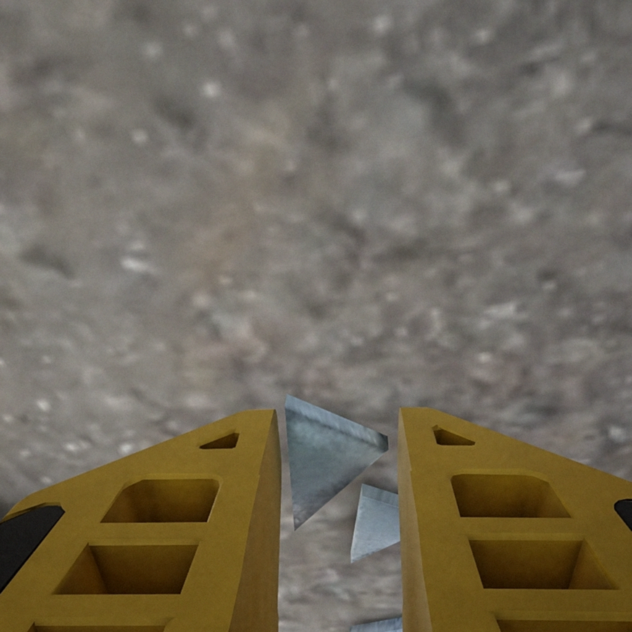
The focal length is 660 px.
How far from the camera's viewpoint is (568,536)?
0.200ft

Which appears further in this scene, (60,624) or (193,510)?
(193,510)

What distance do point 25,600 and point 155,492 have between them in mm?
23

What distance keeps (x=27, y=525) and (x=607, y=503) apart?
58mm

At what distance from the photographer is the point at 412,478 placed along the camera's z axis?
0.236ft

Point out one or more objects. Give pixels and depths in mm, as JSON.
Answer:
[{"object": "steel triangle offcut", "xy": [326, 440], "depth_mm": 94}]

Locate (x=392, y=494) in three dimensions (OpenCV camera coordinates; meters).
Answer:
(0.016, 0.037, 0.135)

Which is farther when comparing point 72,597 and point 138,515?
point 138,515

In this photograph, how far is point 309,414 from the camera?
9.2 centimetres

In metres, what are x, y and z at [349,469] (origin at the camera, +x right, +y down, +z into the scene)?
(0.005, 0.023, 0.098)

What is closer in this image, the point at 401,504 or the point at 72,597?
the point at 72,597

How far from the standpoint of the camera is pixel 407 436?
0.083m

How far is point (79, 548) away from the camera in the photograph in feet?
0.201

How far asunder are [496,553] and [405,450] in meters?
0.023

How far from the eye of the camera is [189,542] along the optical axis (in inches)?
2.44

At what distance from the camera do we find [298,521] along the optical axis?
0.105 metres

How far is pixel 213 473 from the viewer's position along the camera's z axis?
0.244 feet
